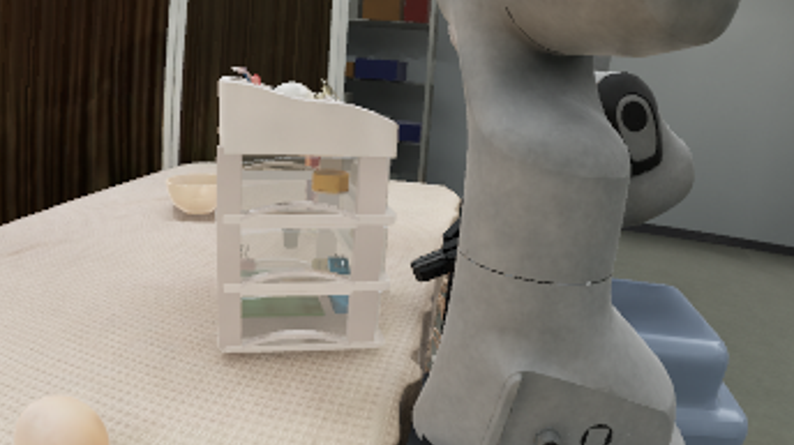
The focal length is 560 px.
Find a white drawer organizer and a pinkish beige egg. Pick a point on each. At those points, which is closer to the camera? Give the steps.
White drawer organizer: pixel (285, 268), depth ≈ 49.2 cm
Pinkish beige egg: pixel (79, 439), depth ≈ 29.0 cm
Comparison: 29.0 < 49.2
Closer: pinkish beige egg
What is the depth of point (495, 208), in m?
0.325
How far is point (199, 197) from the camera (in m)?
0.910
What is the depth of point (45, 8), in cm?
116.3
